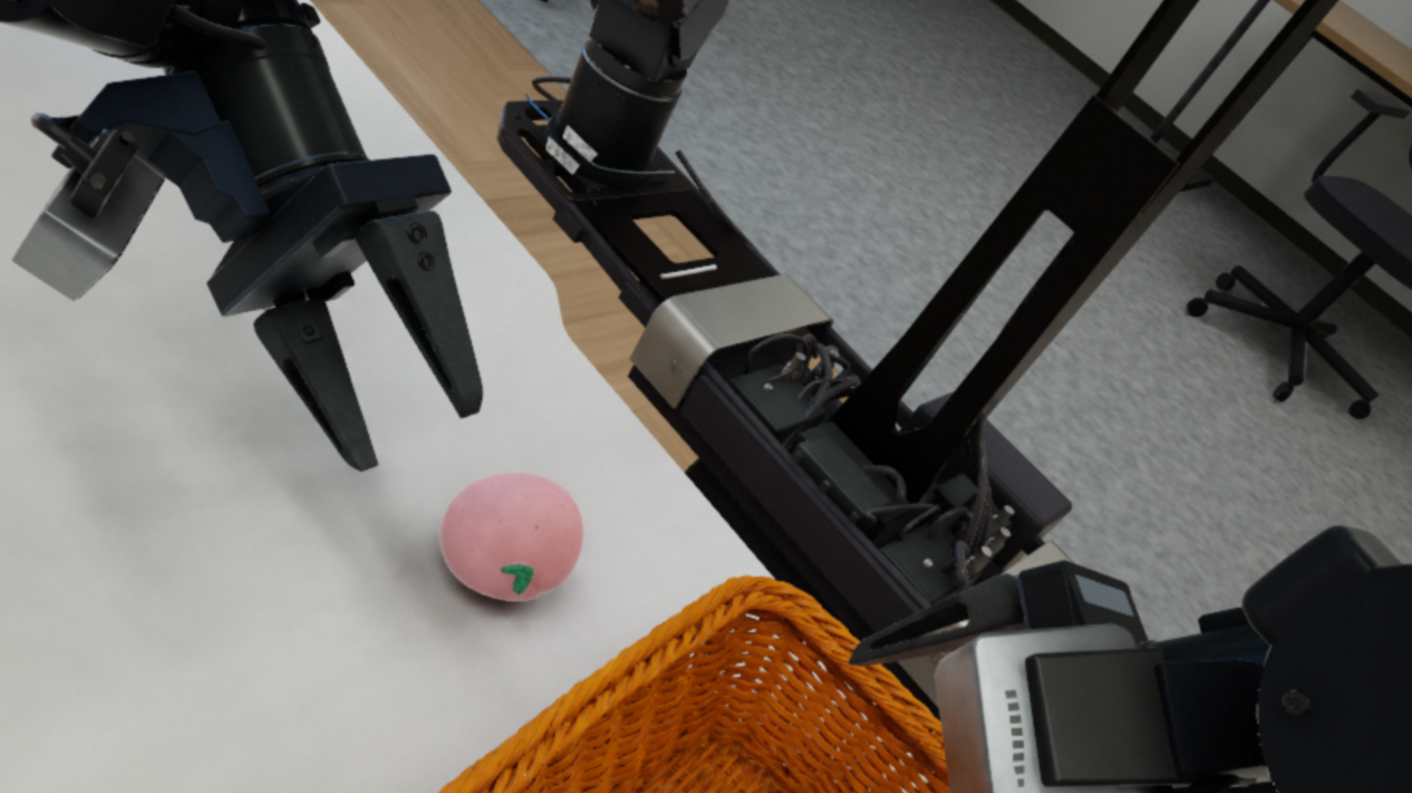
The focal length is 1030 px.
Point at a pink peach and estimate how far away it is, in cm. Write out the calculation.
Location: (508, 526)
Edges: (439, 536), (583, 536)
Size in the image = 583 - 439 = 144 px
True size ≈ 6.9 cm
Distance from the camera = focal length · true size / size in the image = 1030 · 6.9 / 144 = 49.4 cm
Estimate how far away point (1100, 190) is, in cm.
56.8
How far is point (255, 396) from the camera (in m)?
0.53
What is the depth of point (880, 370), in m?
0.70
